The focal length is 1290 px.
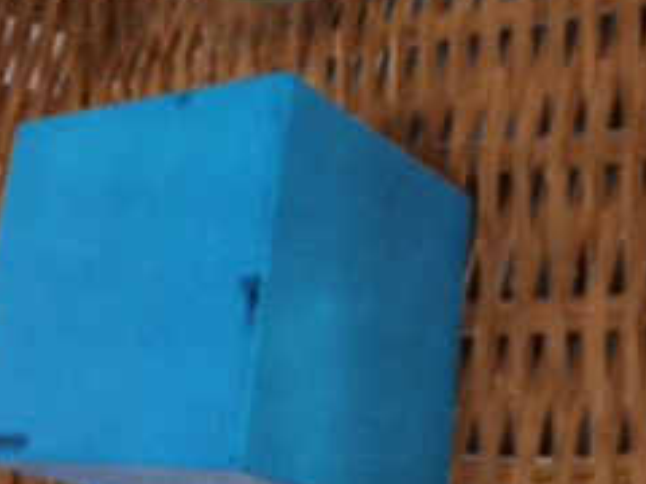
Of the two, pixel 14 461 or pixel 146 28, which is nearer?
pixel 14 461

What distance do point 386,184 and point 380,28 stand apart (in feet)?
0.176

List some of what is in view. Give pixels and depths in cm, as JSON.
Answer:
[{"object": "blue block", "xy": [278, 364], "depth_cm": 15.4}]

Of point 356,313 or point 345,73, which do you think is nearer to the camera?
point 356,313

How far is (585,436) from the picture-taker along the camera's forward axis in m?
0.200

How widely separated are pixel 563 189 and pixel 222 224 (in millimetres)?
60

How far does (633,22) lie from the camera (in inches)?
7.78

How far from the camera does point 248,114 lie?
0.162m

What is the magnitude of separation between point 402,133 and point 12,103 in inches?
3.23

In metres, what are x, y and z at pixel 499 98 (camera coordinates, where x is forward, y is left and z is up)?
(0.205, -0.027, 0.022)

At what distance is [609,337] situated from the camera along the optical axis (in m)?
0.202

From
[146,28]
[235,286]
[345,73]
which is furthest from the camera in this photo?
[146,28]

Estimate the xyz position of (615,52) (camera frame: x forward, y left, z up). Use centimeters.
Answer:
(20.0, -4.4, 2.8)

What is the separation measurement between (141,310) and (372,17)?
8.2 centimetres

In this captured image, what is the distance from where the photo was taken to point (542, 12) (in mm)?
208

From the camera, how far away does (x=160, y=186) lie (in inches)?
6.56

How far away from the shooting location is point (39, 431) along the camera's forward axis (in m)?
0.165

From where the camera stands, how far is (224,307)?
6.07 inches
